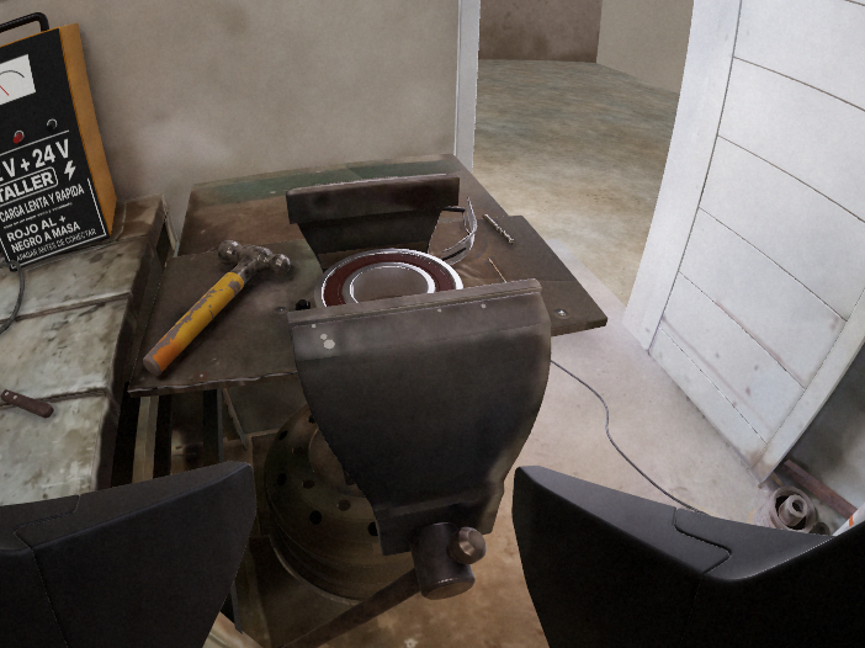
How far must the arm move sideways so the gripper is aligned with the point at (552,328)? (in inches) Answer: 6.1 inches right
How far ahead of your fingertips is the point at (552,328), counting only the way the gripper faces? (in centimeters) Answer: 41.9 centimeters
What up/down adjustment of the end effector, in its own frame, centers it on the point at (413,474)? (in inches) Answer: 2.4 inches down
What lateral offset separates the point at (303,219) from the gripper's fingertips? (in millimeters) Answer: 73 millimeters left
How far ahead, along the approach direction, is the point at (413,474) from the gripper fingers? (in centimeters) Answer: 15.2 centimeters
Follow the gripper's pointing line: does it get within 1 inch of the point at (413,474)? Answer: nope
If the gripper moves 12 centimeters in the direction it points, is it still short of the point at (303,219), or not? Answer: yep
